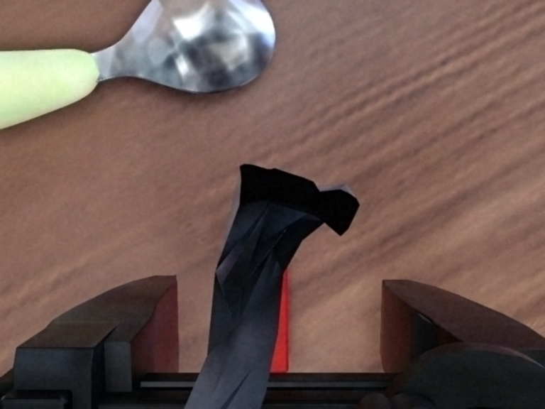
The depth of the spoon @ (236, 36) is 12.6 cm.
The distance from the spot at (238, 11) to the spoon @ (236, 36) is 0.8 cm.
The z-distance from the camera to the spot at (107, 130) is 13.7 cm.
From the viewpoint of this photo, the spot at (283, 16) is 13.4 cm away.
The spot at (238, 11) is farther from the camera than the spot at (244, 201) by 10.3 cm.
As the crow flies, the spot at (107, 130) to the spot at (73, 150) is 1.3 cm.
The camera is separated from the spot at (417, 74) by 13.4 cm.
The direct distance between the spot at (283, 16) and the spot at (300, 334) works out to 10.1 cm.
